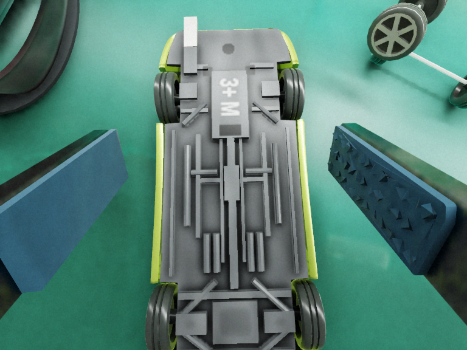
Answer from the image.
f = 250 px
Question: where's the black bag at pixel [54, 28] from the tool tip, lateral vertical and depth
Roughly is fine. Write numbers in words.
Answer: Eight centimetres left / four centimetres up / five centimetres forward

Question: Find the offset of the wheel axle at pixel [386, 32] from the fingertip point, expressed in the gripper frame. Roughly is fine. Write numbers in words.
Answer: Seven centimetres right / four centimetres up / three centimetres forward

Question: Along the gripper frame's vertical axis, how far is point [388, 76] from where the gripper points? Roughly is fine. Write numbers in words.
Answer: Two centimetres up

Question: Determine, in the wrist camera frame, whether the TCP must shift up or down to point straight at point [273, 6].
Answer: Up

